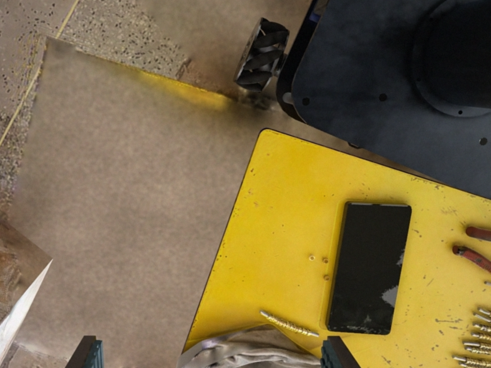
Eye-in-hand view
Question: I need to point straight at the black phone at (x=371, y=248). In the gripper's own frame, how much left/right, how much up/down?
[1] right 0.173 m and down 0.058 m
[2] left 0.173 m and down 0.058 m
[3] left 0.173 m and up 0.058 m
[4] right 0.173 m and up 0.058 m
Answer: [1]

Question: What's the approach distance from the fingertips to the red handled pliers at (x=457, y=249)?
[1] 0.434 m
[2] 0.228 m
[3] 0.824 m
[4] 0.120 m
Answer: [2]

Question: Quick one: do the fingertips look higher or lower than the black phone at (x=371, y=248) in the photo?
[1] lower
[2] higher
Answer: [1]

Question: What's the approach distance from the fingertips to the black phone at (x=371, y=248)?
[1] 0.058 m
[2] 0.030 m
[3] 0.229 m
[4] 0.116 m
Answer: [3]

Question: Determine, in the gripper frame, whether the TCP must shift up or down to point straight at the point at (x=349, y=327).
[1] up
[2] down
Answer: [2]

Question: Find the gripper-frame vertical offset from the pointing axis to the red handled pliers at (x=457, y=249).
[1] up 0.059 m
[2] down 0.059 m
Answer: [2]

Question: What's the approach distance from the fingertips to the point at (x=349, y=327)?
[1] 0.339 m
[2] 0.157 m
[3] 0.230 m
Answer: [3]

